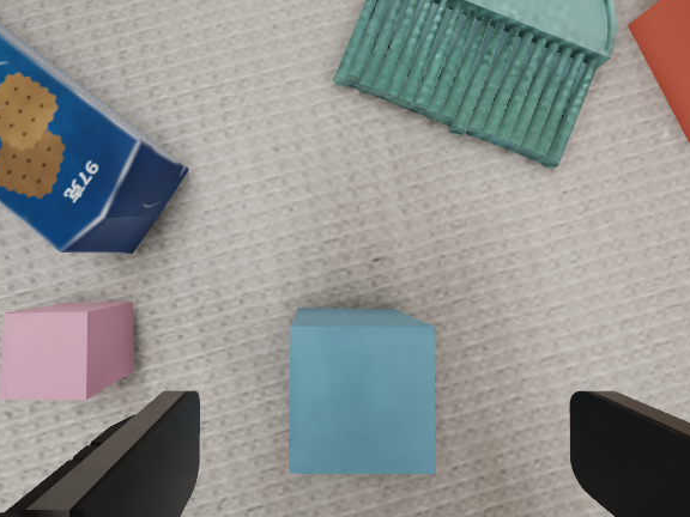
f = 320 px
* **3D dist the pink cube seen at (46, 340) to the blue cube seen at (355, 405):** 12.4 centimeters
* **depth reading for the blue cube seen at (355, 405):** 11.0 centimeters
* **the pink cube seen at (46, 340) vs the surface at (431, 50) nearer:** the pink cube seen at (46, 340)
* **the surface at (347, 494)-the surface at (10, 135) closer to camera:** the surface at (10, 135)
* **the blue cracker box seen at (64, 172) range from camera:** 10.9 centimeters
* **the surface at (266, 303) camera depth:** 15.7 centimeters
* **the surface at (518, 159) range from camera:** 17.4 centimeters
